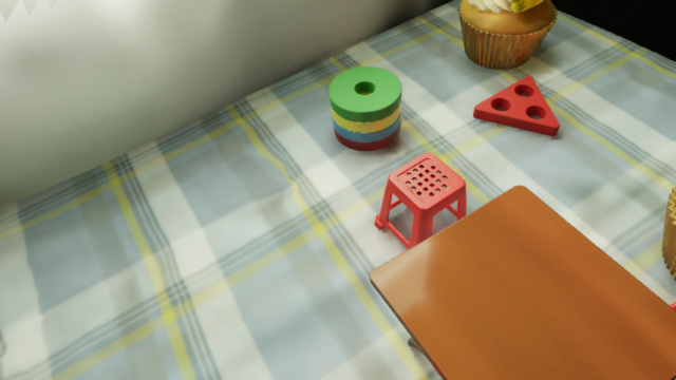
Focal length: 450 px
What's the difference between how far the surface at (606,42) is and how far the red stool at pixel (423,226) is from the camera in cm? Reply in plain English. by 13.0 centimeters
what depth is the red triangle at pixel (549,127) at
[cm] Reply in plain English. Roughly 27.7 centimeters.
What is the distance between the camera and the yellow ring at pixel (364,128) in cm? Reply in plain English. The depth is 26.9 centimeters.
